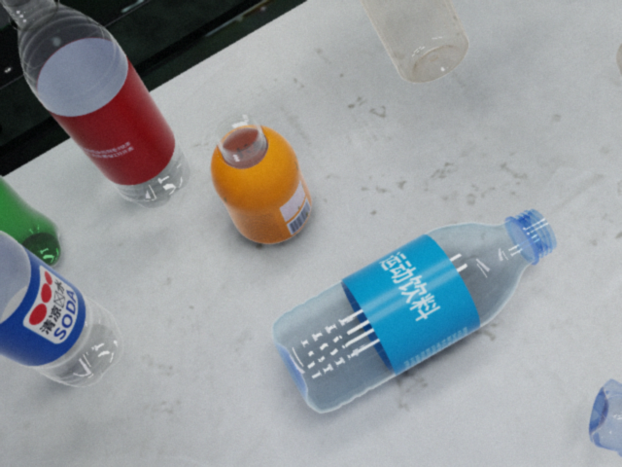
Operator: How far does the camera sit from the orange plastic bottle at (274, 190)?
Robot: 49.3 cm
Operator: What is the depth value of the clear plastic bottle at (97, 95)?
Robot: 45.3 cm
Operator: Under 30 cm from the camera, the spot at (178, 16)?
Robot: nope
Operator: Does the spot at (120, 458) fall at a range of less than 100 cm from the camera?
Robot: yep
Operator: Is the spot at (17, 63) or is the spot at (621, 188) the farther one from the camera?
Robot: the spot at (17, 63)
